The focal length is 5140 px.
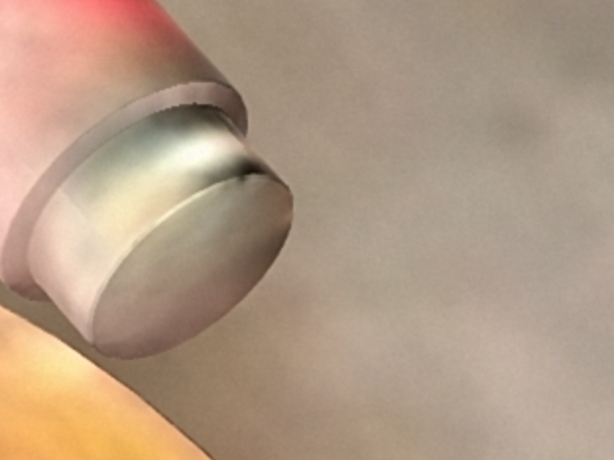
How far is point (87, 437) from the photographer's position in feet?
1.565

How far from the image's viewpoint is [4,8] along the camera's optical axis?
486mm

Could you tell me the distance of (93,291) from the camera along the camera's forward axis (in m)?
0.480

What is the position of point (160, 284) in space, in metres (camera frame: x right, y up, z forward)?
(-0.014, -0.005, 0.485)

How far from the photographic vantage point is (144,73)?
0.483m

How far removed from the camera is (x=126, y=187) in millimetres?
479

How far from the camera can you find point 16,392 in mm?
480

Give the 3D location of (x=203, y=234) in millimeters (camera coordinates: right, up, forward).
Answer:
(-10, 0, 484)

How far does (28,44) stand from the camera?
0.484m

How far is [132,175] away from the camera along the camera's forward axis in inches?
18.86

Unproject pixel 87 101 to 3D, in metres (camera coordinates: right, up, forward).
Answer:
(-0.021, 0.012, 0.480)

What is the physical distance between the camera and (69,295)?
48.3cm
